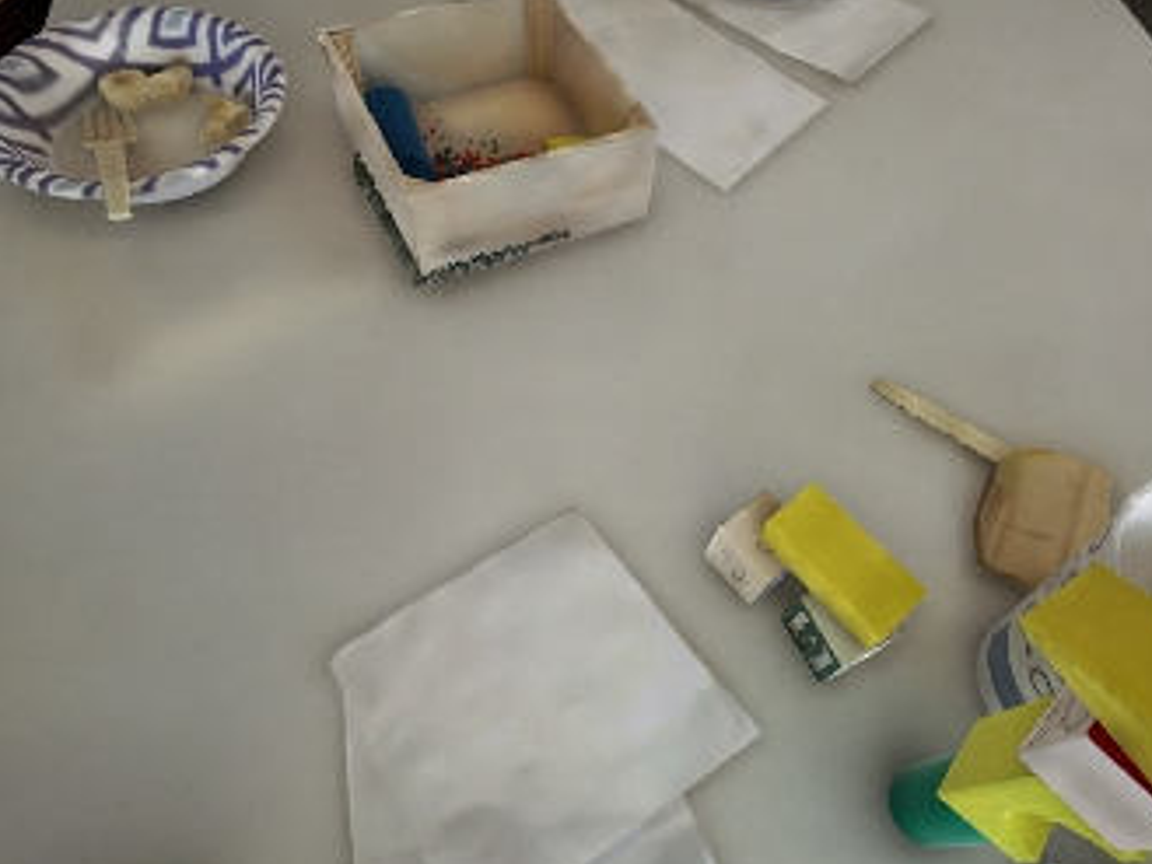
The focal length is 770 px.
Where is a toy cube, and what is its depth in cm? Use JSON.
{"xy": [845, 648], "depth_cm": 29.2}
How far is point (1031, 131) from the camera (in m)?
0.510
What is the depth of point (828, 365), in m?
0.397
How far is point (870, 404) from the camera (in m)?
0.387
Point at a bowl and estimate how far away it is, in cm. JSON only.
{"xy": [64, 61], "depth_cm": 42.3}
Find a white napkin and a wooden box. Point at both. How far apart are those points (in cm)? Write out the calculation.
White napkin: pixel (512, 844), depth ~ 27.3 cm
Wooden box: pixel (481, 54), depth ~ 45.0 cm
Difference in the image plane ~ 37.0 cm
Depth difference = 45.0 - 27.3 = 17.7 cm
Total distance = sqrt(difference in the image plane**2 + depth difference**2) = sqrt(37.0**2 + 17.7**2) = 41.0 cm
